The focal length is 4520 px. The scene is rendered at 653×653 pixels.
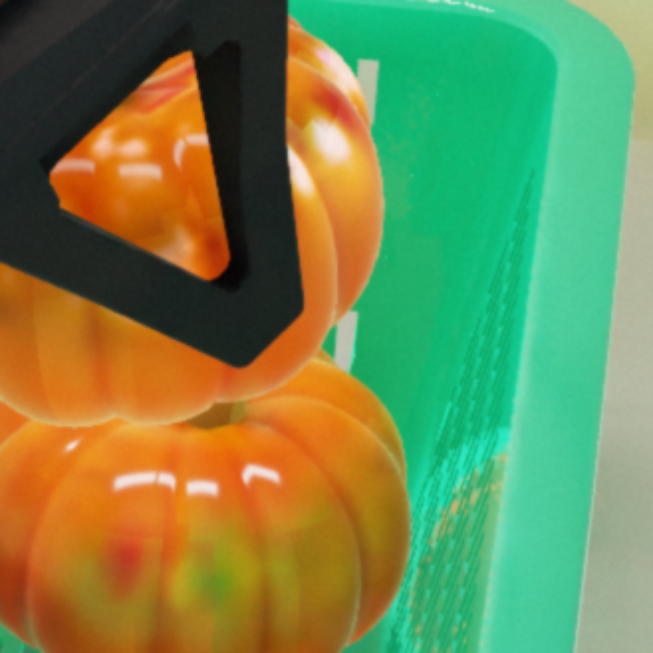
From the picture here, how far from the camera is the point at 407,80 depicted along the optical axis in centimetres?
89.0

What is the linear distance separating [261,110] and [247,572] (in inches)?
7.08

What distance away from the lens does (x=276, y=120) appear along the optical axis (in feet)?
2.197

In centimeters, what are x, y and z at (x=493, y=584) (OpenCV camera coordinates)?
(2.7, 4.1, 72.5)

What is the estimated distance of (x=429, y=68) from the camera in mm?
889

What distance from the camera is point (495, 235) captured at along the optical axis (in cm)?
88.5

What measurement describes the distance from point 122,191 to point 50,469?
16.0 centimetres

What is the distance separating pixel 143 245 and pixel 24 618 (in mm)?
179

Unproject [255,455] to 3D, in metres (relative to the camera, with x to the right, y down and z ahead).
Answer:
(-0.013, 0.024, 0.835)

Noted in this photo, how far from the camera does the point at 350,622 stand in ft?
2.769

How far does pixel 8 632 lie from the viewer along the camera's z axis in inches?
34.51

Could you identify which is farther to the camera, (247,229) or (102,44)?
(247,229)

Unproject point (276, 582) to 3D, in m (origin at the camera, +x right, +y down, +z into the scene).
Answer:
(-0.009, 0.047, 0.831)

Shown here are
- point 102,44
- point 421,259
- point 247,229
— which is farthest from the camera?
point 421,259

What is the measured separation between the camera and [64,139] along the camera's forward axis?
0.646 metres

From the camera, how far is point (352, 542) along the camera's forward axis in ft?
2.750

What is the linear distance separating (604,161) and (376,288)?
83 millimetres

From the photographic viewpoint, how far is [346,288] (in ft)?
2.339

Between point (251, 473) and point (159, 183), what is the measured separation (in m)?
0.155

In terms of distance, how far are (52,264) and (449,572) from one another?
165 millimetres

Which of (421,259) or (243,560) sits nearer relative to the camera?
(243,560)

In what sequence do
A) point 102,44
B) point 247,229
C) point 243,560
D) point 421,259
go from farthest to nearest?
point 421,259 > point 243,560 > point 247,229 > point 102,44

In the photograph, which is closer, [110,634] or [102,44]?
[102,44]
